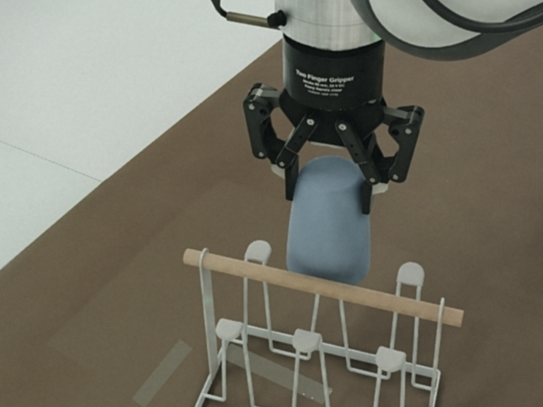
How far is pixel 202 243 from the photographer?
0.969 meters

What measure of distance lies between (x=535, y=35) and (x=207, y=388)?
901mm

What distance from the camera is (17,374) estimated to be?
32.69 inches

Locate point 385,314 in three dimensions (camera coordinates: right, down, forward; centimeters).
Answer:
(12.9, 12.6, 87.7)

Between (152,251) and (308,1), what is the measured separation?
1.725ft

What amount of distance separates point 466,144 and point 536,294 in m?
0.293

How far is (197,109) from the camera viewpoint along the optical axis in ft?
3.921

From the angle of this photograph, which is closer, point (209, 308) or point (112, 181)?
point (209, 308)

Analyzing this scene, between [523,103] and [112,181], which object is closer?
[112,181]

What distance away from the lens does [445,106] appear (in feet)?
3.929

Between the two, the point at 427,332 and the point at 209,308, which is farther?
the point at 427,332

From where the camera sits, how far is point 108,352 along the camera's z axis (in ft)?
2.788

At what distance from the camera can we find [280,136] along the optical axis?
114.9 centimetres

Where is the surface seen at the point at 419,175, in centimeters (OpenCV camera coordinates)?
(20.4, -3.8, 107.4)

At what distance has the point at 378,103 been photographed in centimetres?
58.5

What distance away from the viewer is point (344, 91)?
0.554 m

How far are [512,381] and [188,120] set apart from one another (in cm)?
61.1
